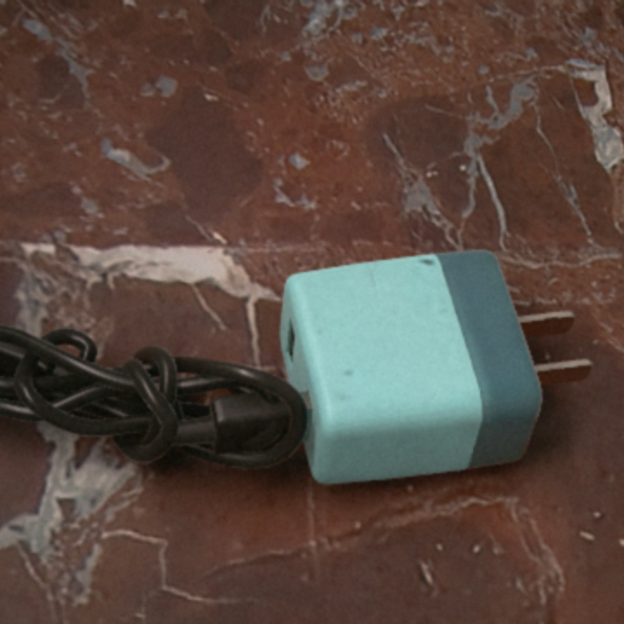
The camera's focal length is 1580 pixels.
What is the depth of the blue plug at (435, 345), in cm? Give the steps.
Actual span: about 4.5 cm
Endpoints: (424, 255), (451, 471)
Apparent span = sqrt((451 - 424)^2 + (471 - 255)^2) = 218 px
Distance from the camera = focal length * actual span / apparent span = 1580 * 4.5 / 218 = 32.6 cm
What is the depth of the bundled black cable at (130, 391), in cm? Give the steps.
Actual span: about 2.0 cm
Endpoints: (119, 448), (139, 348)
Apparent span = sqrt((139 - 119)^2 + (448 - 348)^2) = 102 px
Distance from the camera = focal length * actual span / apparent span = 1580 * 2.0 / 102 = 31.0 cm
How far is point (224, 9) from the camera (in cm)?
39.3
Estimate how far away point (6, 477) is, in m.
0.31
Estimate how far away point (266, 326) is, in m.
0.34
